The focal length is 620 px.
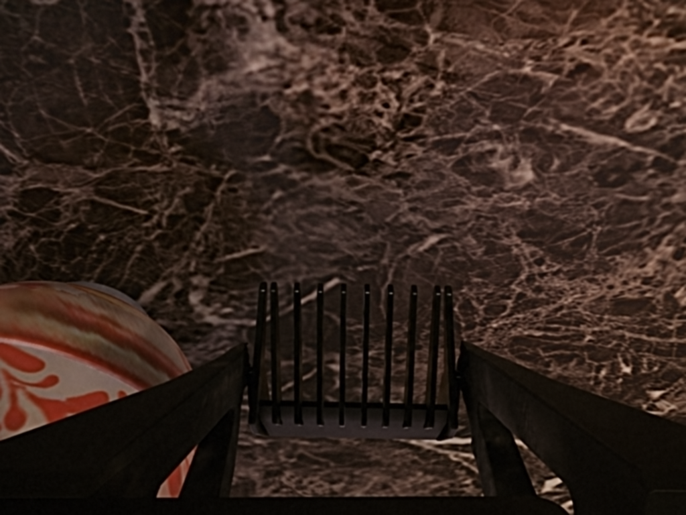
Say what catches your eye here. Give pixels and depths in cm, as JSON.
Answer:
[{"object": "black clipper guard comb", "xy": [393, 418], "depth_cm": 14.1}]

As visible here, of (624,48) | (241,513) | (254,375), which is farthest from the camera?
(624,48)

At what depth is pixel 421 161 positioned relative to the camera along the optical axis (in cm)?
18.6

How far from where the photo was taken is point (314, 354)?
24.0 centimetres

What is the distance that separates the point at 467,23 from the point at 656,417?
112 millimetres

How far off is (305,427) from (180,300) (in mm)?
93

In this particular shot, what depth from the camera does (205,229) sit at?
0.204 metres

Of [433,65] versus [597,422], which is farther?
[433,65]

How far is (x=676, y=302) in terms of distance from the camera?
218 mm

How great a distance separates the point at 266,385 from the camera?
15.3 centimetres

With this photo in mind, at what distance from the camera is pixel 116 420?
8.5 cm

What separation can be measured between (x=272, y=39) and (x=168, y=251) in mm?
83

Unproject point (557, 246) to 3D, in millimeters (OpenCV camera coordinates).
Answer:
(71, -4, 204)

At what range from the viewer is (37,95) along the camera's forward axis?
0.578ft

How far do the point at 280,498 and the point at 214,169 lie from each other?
0.141 metres

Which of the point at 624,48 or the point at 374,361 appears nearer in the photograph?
the point at 624,48

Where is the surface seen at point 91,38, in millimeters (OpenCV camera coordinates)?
(-68, -59, 165)

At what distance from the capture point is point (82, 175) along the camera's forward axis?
0.631ft
